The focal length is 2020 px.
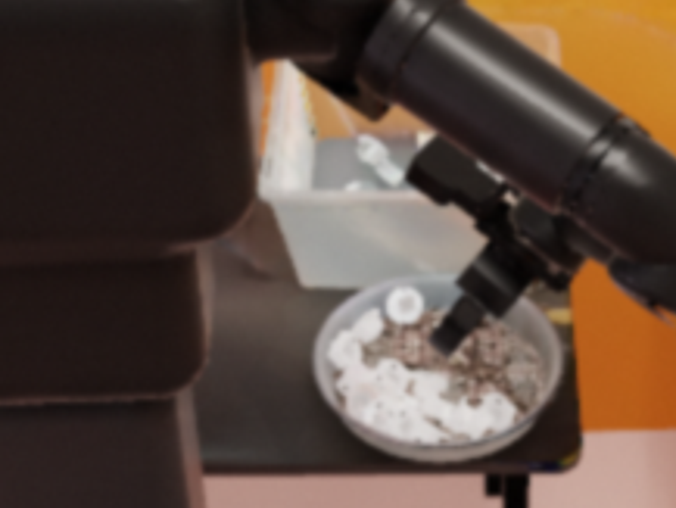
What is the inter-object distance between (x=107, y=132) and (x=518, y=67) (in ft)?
0.905

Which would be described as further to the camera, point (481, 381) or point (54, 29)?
point (481, 381)

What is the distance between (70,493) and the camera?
1.623m

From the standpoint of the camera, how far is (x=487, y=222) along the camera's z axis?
69.55 inches

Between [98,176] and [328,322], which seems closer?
[98,176]

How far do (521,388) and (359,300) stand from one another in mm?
183

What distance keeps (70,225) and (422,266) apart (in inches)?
25.24

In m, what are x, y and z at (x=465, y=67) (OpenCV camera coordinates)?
(0.085, -0.125, 1.354)

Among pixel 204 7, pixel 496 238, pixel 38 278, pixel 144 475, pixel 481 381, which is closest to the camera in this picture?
pixel 204 7

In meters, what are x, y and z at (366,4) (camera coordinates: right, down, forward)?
(0.019, -0.167, 1.365)

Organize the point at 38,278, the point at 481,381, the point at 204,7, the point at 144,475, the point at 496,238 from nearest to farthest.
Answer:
the point at 204,7, the point at 38,278, the point at 144,475, the point at 496,238, the point at 481,381

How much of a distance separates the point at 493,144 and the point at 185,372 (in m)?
0.325

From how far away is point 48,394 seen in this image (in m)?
1.539

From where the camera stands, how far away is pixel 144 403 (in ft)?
5.144

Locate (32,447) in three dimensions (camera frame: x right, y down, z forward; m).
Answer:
(-0.234, 0.149, 1.587)

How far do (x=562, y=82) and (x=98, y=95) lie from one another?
12.03 inches

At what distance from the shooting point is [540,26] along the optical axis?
6.941 ft

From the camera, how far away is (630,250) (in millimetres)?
1350

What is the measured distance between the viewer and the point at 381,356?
76.12 inches

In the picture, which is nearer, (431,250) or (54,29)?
(54,29)

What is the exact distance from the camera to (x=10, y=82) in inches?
52.96

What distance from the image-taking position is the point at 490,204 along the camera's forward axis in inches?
68.77

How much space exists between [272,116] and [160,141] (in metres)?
0.649
